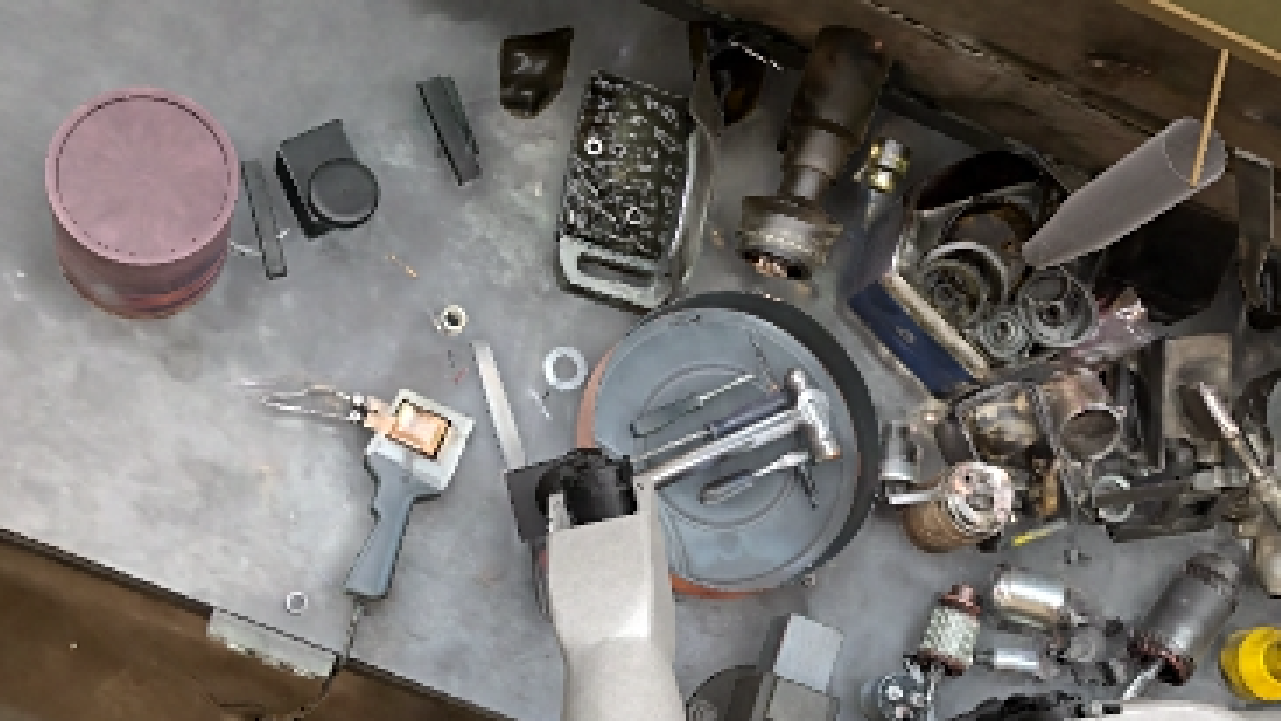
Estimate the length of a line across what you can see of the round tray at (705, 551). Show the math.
Physical span ≈ 32.3 cm
Edge pixels: (654, 311), (825, 565)
Span in pixels = √((825 - 654)² + (565 - 311)²) = 306 px
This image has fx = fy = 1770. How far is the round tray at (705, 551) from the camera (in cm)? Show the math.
Depth = focal length · physical span / span in pixels = 1770 · 32.3 / 306 = 186.8 cm
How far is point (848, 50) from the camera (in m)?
1.877
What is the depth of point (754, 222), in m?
1.854
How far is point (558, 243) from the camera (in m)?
1.872
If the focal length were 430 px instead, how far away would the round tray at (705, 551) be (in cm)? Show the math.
Depth = focal length · physical span / span in pixels = 430 · 32.3 / 306 = 45.4 cm
